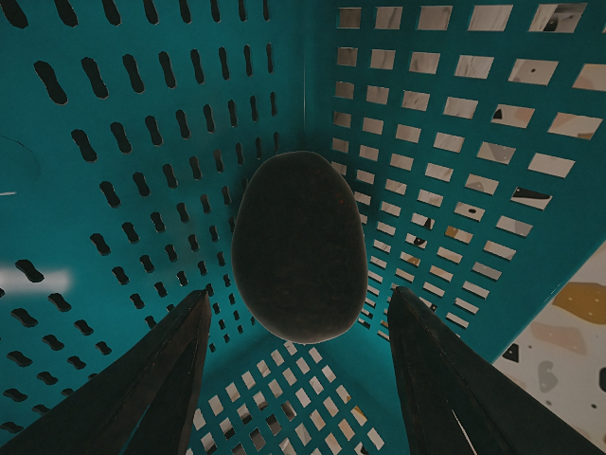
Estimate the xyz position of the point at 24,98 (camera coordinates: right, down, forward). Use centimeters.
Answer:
(-6.4, -3.0, 6.2)

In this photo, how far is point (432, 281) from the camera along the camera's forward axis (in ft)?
0.383

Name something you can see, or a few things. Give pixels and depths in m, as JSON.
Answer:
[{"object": "black avocado", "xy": [276, 273], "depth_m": 0.100}, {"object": "turquoise plastic basket", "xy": [58, 239], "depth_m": 0.079}]

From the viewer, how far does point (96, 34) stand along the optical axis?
6.4cm

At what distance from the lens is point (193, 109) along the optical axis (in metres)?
0.086

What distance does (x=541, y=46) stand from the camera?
64 mm

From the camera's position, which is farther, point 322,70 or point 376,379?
point 376,379

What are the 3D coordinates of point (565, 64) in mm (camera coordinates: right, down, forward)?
(61, -38, 62)

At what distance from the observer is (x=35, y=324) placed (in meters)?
0.087

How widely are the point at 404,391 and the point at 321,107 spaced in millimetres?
107

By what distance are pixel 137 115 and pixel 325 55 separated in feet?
0.218

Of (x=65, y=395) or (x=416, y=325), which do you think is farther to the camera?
(x=65, y=395)

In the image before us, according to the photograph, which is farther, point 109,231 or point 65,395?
point 65,395

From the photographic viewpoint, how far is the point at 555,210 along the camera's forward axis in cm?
7.7

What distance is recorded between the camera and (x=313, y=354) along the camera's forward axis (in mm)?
270

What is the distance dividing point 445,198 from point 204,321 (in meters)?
0.099

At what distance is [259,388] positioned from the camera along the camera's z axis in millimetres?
159

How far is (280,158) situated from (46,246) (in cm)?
7.6
